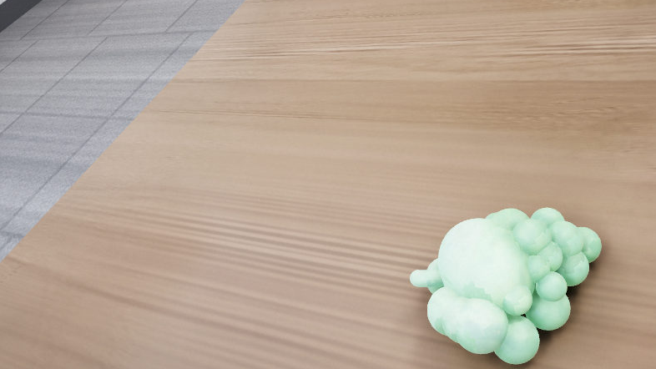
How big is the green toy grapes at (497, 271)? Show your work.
Physical size ≈ 5.6 cm
Opposite edges: (442, 241), (569, 312)
Size in the image = sqrt((569 - 442)^2 + (312 - 241)^2) = 145 px
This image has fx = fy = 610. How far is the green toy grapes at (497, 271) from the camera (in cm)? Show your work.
Distance from the camera = focal length * physical size / size in the image = 610 * 5.6 / 145 = 23.6 cm
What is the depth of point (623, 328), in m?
0.237
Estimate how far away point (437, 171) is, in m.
0.332
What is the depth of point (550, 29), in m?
0.393
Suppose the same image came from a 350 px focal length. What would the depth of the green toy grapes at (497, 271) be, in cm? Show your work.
Distance from the camera = focal length * physical size / size in the image = 350 * 5.6 / 145 = 13.5 cm
